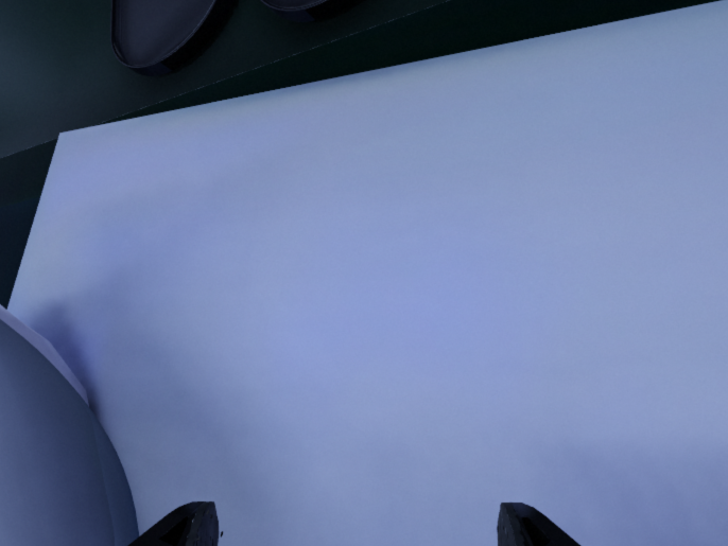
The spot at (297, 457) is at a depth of 10.2 in.
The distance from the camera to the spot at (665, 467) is 7.5 in.
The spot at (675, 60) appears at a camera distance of 8.8 in.
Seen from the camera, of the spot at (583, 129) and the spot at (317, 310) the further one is the spot at (317, 310).
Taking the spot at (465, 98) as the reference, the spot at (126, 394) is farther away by 2.2 in.
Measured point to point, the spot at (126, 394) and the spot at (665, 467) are 8.8 in apart.
